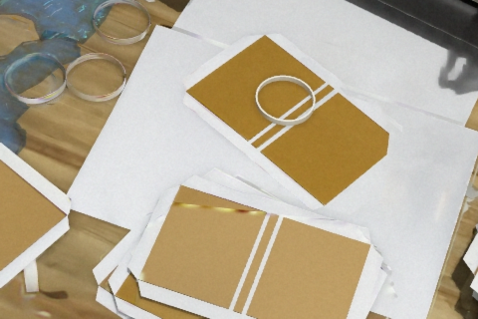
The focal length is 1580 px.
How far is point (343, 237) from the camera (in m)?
2.01
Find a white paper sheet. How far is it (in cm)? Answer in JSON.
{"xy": [116, 173], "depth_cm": 203.6}
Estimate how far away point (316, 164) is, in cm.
209.2
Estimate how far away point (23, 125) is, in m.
2.07
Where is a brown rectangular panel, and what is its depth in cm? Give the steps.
Position in the image: (294, 271)
Endpoints: (145, 229), (370, 298)
Size in pixels = √((370 − 145)² + (298 − 229)²) = 235 px
Actual size ≈ 29.3 cm
Distance from the camera = focal length × actual size / size in pixels = 1580 × 29.3 / 235 = 197.0 cm
